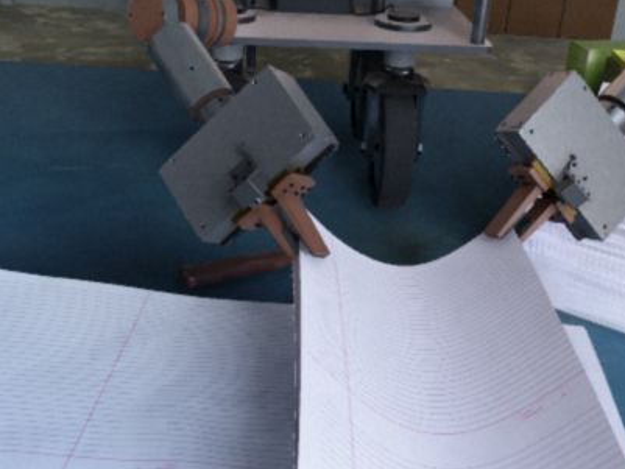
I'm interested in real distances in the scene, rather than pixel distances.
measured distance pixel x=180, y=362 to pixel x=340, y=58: 1.52 m
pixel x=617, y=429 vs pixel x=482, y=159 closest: Pixel x=617, y=429
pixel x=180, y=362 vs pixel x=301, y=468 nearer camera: Pixel x=301, y=468
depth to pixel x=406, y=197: 1.32 m
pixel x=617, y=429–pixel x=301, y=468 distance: 0.39 m
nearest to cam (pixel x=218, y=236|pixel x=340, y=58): Pixel x=218, y=236
